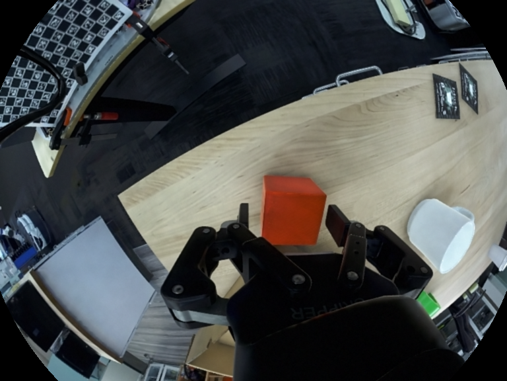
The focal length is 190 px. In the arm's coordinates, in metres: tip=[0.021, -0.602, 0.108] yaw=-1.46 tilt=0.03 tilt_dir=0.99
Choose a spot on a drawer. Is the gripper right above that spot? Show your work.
Drawer: pixel (352, 72)
Spot straight below the gripper: (283, 196)
Gap right in the picture ≈ 0.131 m
Gap up in the picture ≈ 0.187 m
Picture right, in the arm's axes = (cos(yaw), sin(yaw)) = (cos(-1.46), sin(-1.46)) = (0.111, -0.994)
Picture up, in the arm's axes = (-sin(yaw), cos(yaw)) = (0.994, 0.111)
Move = gap right × picture right + gap up × picture up = 0.131 × (0.111, -0.994) + 0.187 × (0.994, 0.111) = (0.200, -0.109) m
New position = tip + move = (0.021, -0.602) + (0.200, -0.109) = (0.221, -0.711) m
Length of the move = √(0.200² + (-0.109)²) = 0.228 m
Lined up (within 0.02 m)? 0.228 ≥ 0.02, so no
